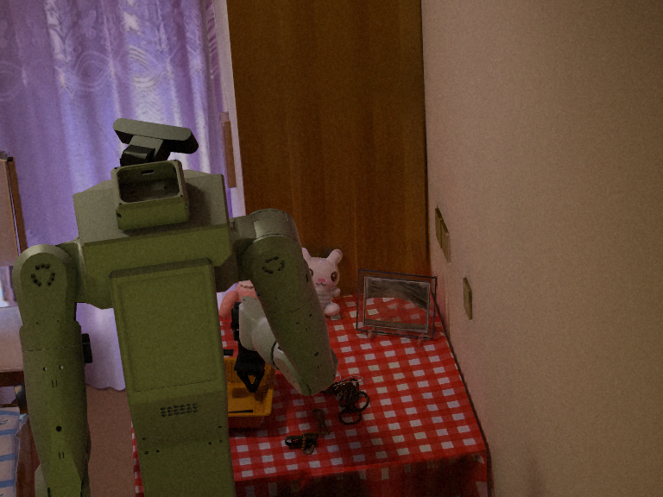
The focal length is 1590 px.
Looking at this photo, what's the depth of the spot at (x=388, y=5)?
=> 3.95 m
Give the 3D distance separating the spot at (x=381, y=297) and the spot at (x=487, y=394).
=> 0.56 m
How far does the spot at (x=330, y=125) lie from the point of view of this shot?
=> 4.09 m
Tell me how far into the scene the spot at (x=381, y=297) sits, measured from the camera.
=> 4.12 m
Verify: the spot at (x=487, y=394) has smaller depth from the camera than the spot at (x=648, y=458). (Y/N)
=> N
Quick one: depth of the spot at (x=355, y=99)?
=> 4.06 m
